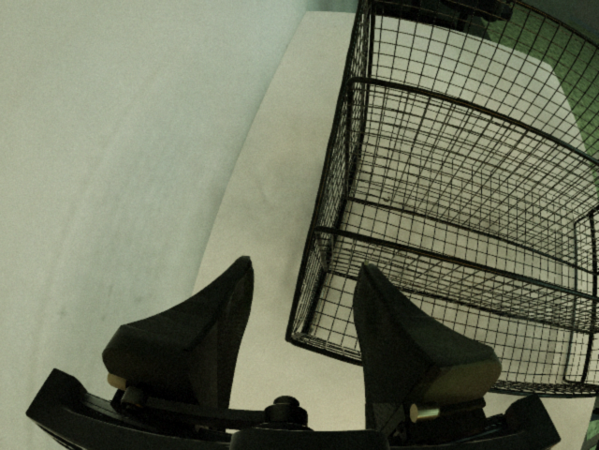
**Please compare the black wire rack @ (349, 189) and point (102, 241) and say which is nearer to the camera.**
point (102, 241)

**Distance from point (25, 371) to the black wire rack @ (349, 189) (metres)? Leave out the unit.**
0.318

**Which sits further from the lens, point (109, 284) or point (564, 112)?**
point (564, 112)

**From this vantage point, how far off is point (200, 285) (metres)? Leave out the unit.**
0.311

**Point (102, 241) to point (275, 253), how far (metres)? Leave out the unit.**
0.188

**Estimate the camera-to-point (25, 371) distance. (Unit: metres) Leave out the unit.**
0.097

